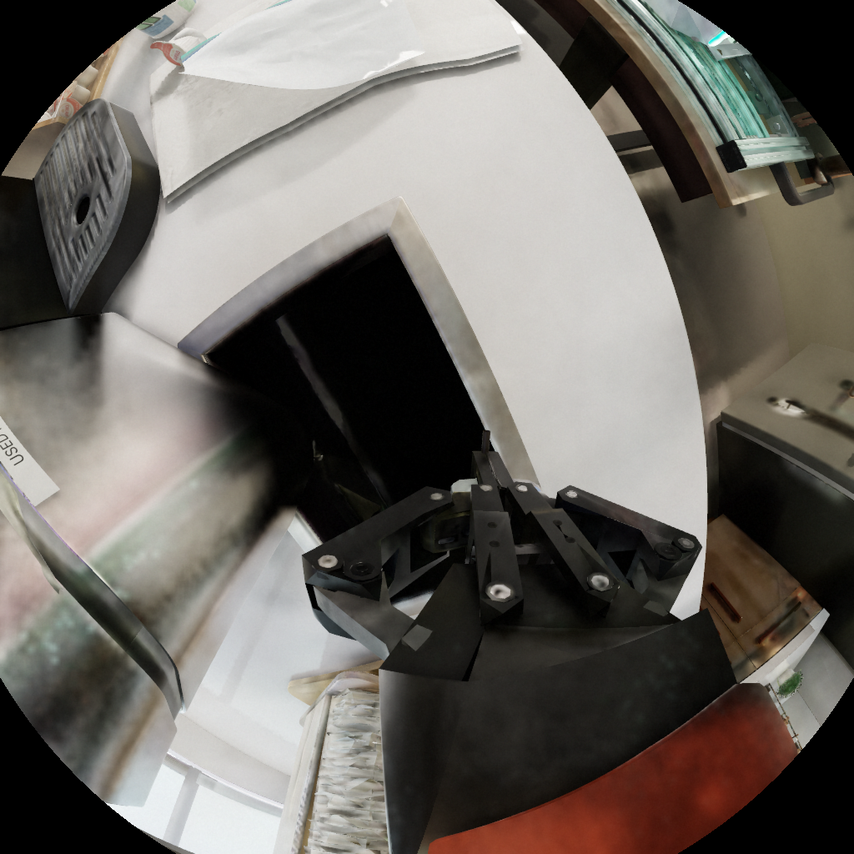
Question: How far does the TCP still need to travel forward to reach the level of the drip tray located at [87, 242]?
Answer: Ignoring sideways offset, the drip tray located at [87, 242] is ahead of the fingertips along the approach axis by 1.1 cm.

Question: State the up/down offset of the clear plastic bag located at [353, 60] from the gripper's pointing line in the gripper's frame.
Answer: The vertical component of the clear plastic bag's offset from the gripper axis, in the wrist image, is 24.9 cm up.

Question: To aim at the drip tray located at [87, 242], where should the TCP go, across and up or down?
Answer: The gripper is lined up with the drip tray located at [87, 242] once it moves 27.1 cm to the left and 15.9 cm up.

Question: Identify whether the clear plastic bag is left or right of the gripper in the image.
Answer: From the hand's current position, the clear plastic bag is to the left.

Question: Measured only along the gripper's pointing direction, how far away from the fingertips is the clear plastic bag?
Answer: Measured along the approach axis, the fingertips are short of the clear plastic bag by 2.6 cm.

